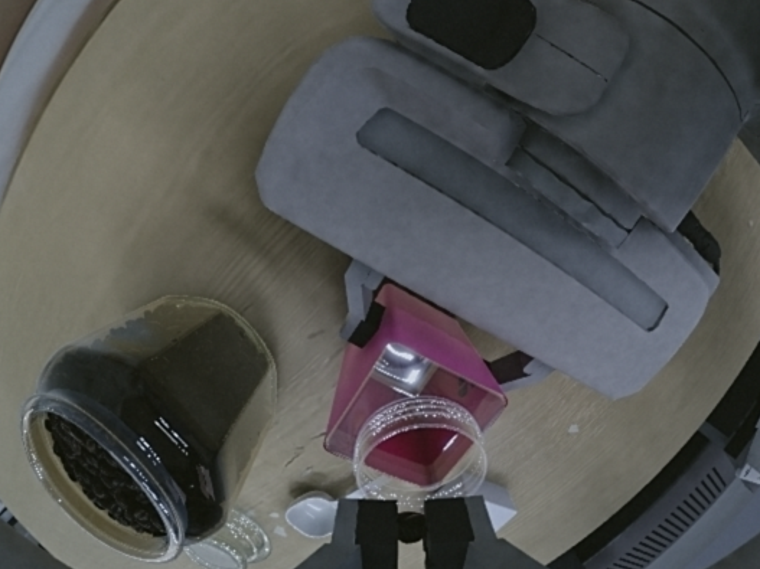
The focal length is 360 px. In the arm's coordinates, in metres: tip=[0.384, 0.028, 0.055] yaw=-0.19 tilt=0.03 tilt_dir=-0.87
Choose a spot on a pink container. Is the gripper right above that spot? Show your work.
Pink container: pixel (410, 382)
Spot straight below the gripper: (392, 331)
Gap right in the image ~ 0.002 m
Gap up in the image ~ 0.020 m, ignoring height (the point only appears below the landing spot because of the viewpoint)
Image right, in the arm's axes = (cos(yaw), sin(yaw)) = (cos(-0.19), sin(-0.19)) = (0.982, -0.189)
Image up, in the arm's axes = (-sin(yaw), cos(yaw)) = (0.189, 0.982)
Move = gap right * image right + gap up * image up = 0.002 * (0.982, -0.189) + 0.020 * (0.189, 0.982) = (0.006, 0.019) m
New position = tip + move = (0.384, 0.028) + (0.006, 0.019) = (0.390, 0.047) m
Length of the move = sqrt(0.006**2 + 0.019**2) = 0.01992 m
Lined up (within 0.02 m)? 0.01992 < 0.02, so yes
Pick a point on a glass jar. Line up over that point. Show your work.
Glass jar: pixel (166, 386)
Spot straight below the gripper: (392, 331)
Gap right in the image ~ -0.093 m
Gap up in the image ~ 0.010 m, ignoring height (the point only appears below the landing spot because of the viewpoint)
Image right, in the arm's axes = (cos(yaw), sin(yaw)) = (cos(-0.19), sin(-0.19)) = (0.982, -0.189)
Image up, in the arm's axes = (-sin(yaw), cos(yaw)) = (0.189, 0.982)
Move = gap right * image right + gap up * image up = -0.093 * (0.982, -0.189) + 0.010 * (0.189, 0.982) = (-0.089, 0.027) m
New position = tip + move = (0.384, 0.028) + (-0.089, 0.027) = (0.295, 0.055) m
Length of the move = sqrt((-0.089)**2 + 0.027**2) = 0.093 m
Lined up already (within 0.02 m)? 0.093 >= 0.02, so no
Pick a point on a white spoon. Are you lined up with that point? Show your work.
White spoon: pixel (320, 506)
Spot straight below the gripper: (392, 331)
Gap right in the image ~ -0.059 m
Gap up in the image ~ -0.162 m
Image right, in the arm's axes = (cos(yaw), sin(yaw)) = (cos(-0.19), sin(-0.19)) = (0.982, -0.189)
Image up, in the arm's axes = (-sin(yaw), cos(yaw)) = (0.189, 0.982)
Move = gap right * image right + gap up * image up = -0.059 * (0.982, -0.189) + (-0.162) * (0.189, 0.982) = (-0.089, -0.148) m
New position = tip + move = (0.384, 0.028) + (-0.089, -0.148) = (0.295, -0.120) m
Length of the move = sqrt((-0.089)**2 + (-0.148)**2) = 0.173 m
Lined up (within 0.02 m)? 0.173 >= 0.02, so no
